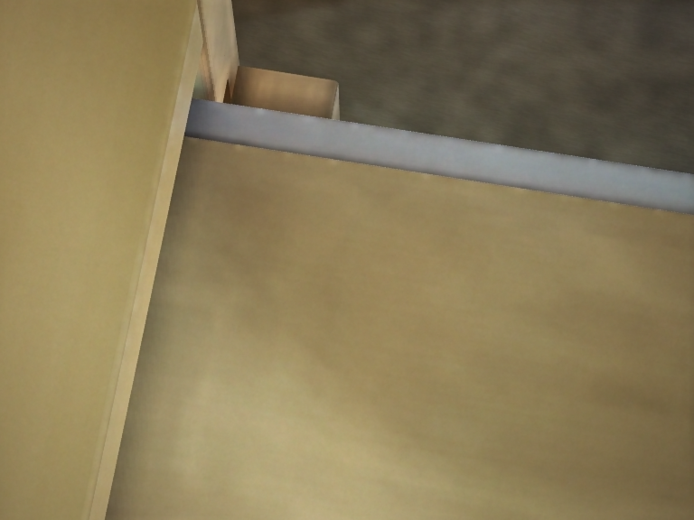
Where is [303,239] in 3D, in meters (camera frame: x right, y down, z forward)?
(-0.007, -0.003, 0.468)

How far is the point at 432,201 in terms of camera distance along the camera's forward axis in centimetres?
46.9

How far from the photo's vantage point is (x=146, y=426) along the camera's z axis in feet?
1.501

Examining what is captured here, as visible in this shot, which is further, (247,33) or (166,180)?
(247,33)

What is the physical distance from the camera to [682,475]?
1.488 feet

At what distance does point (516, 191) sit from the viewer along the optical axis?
1.541 feet

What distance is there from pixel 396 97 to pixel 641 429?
33.5 cm

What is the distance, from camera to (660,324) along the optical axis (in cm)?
46.2

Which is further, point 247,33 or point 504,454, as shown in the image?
point 247,33

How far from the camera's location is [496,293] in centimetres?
46.4

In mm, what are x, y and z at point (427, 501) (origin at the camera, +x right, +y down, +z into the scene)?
(13, 39, 453)

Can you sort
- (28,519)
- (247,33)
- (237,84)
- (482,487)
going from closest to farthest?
1. (28,519)
2. (482,487)
3. (237,84)
4. (247,33)

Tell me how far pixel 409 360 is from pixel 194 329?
3.6 centimetres

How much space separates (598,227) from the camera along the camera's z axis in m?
0.467

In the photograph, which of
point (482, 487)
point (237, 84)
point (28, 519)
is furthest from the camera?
point (237, 84)

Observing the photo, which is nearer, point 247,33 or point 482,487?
point 482,487

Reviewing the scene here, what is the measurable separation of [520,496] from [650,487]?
2.1 centimetres

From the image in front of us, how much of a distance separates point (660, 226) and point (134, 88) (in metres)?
0.094

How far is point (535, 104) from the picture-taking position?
2.519ft

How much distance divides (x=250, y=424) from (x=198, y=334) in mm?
18

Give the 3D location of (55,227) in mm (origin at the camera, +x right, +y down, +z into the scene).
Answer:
(-45, -5, 431)

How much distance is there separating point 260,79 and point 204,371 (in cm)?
6.8

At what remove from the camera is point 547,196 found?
0.469m
